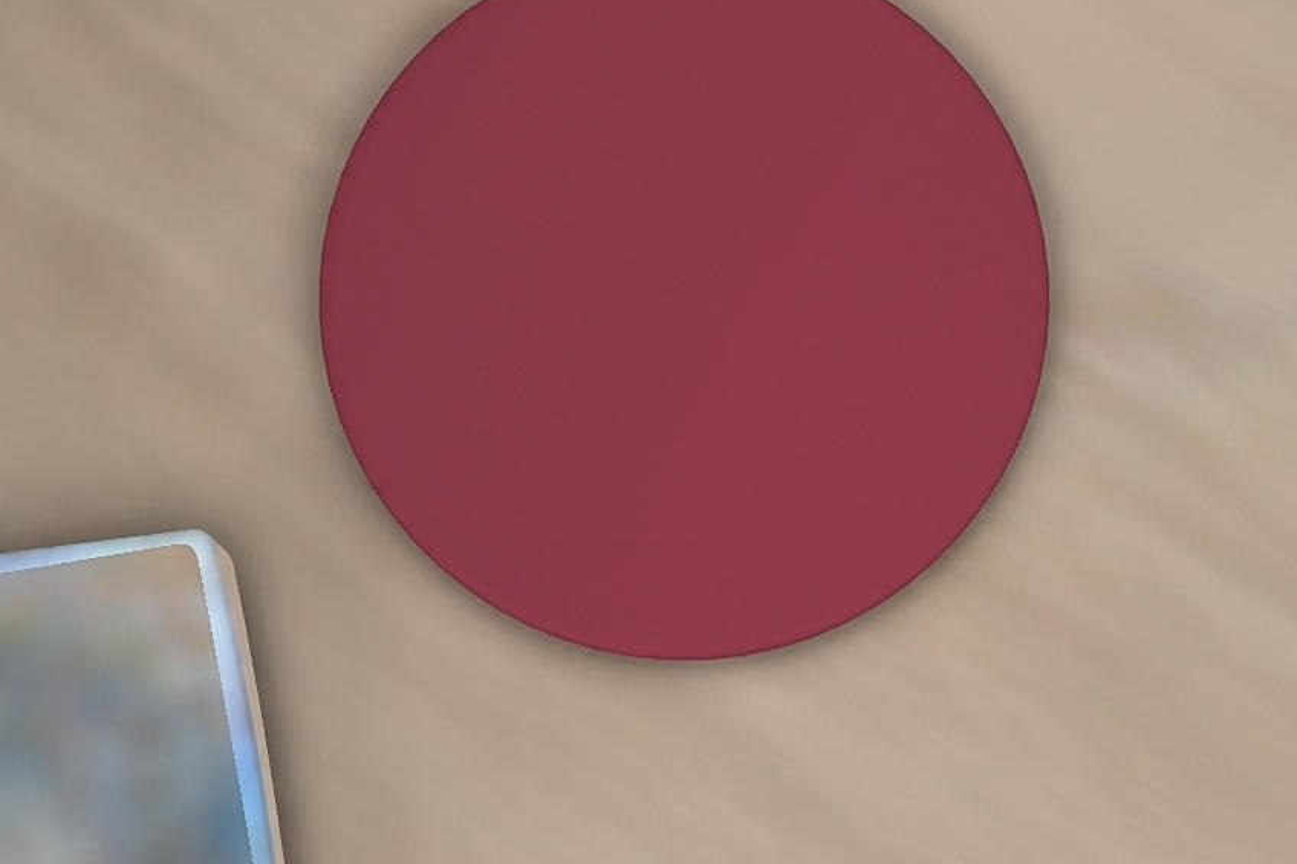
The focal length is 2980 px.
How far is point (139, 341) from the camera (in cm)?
37.0
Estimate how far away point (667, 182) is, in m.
0.37
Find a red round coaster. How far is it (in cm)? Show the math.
Position in the image: (825, 276)
Endpoints: (428, 42), (940, 555)
Apparent size = √((940 − 428)² + (555 − 42)²) = 725 px
Physical size ≈ 9.0 cm
Depth = focal length × physical size ÷ apparent size = 2980 × 9.0 ÷ 725 = 37.0 cm
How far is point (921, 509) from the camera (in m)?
0.36
